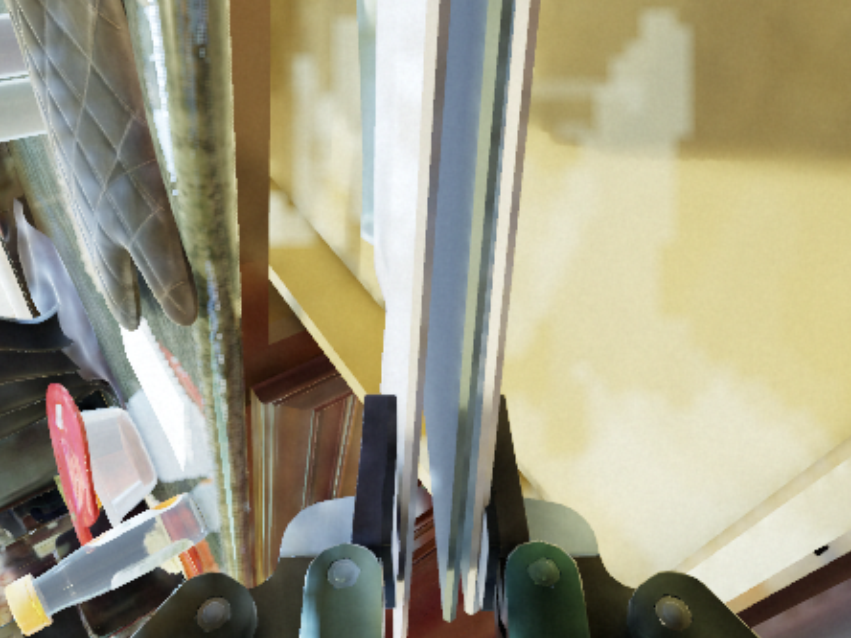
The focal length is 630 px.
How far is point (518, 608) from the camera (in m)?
0.094
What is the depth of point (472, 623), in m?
1.350
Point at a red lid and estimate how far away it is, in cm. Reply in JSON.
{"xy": [77, 464], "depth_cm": 81.0}
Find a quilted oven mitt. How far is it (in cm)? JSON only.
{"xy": [125, 200], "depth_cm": 34.9}
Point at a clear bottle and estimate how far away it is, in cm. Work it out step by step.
Location: (161, 529)
Endpoints: (107, 530), (132, 579)
Span in pixels = sqrt((132 - 107)^2 + (579 - 530)^2) = 55 px
Actual span: about 5.5 cm
Distance from the camera = focal length * actual span / span in pixels = 630 * 5.5 / 55 = 63.0 cm
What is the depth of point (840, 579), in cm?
22.2
